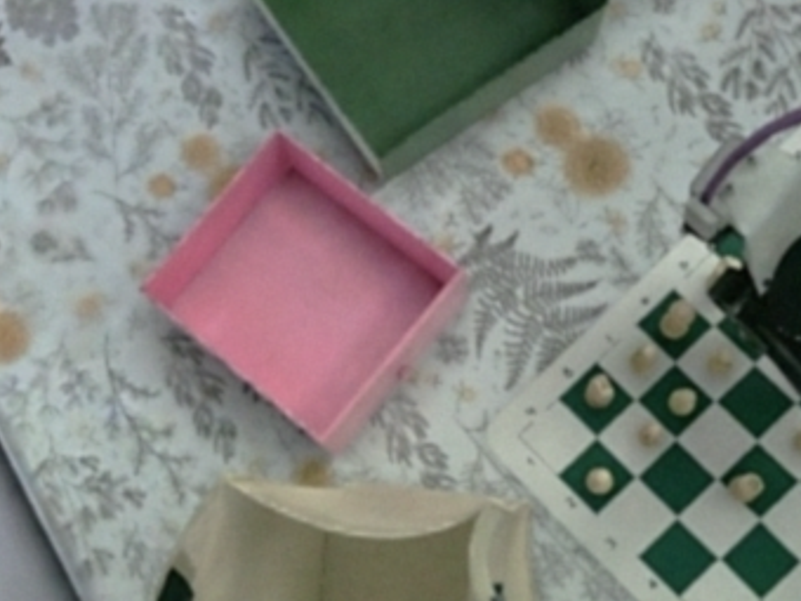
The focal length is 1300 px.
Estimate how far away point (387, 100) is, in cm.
96.1
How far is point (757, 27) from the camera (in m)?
0.932
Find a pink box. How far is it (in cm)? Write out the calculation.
Pixel: (241, 286)
Edge pixels: (212, 204), (410, 372)
Size in pixels = √((410 - 212)² + (372 - 204)²) = 260 px
Real size ≈ 17.9 cm
Depth = focal length · real size / size in pixels = 1300 · 17.9 / 260 = 89.5 cm
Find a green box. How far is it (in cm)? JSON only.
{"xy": [465, 20], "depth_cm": 96.4}
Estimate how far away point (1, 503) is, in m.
0.979
